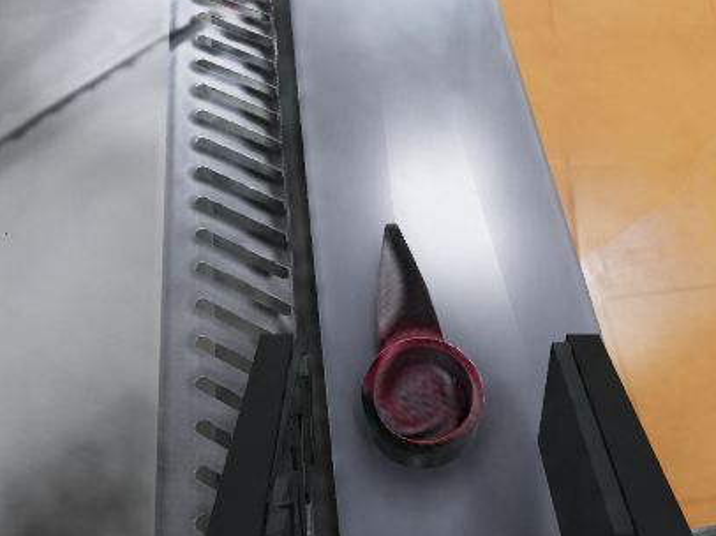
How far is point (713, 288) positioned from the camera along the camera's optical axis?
1.09m

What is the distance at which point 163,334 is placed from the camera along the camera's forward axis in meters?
0.25

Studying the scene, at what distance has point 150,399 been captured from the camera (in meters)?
0.24

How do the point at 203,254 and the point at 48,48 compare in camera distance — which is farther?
the point at 48,48

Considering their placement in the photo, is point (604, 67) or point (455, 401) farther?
point (604, 67)

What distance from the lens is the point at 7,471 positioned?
226 mm

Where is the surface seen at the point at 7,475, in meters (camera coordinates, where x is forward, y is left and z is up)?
(0.226, 0.102, -0.060)

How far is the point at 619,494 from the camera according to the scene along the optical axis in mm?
115

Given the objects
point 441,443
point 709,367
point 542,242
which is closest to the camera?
point 441,443

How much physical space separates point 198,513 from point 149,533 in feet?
0.05

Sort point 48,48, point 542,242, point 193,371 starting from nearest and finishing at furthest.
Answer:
point 542,242 < point 193,371 < point 48,48

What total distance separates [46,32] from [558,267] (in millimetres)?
238

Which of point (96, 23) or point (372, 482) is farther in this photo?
point (96, 23)

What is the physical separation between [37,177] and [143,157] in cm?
3.9

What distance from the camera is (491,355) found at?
197 mm

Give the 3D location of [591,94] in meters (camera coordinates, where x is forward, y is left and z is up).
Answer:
(1.277, -0.399, 0.297)

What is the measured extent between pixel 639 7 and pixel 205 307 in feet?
4.38

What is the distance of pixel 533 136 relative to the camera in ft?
0.77

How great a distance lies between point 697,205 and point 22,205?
3.599 ft

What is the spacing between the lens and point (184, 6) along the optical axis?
32.5cm

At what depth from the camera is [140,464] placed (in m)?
0.23

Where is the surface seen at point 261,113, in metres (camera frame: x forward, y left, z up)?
(0.350, 0.044, 0.071)

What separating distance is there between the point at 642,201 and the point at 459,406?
3.517 ft
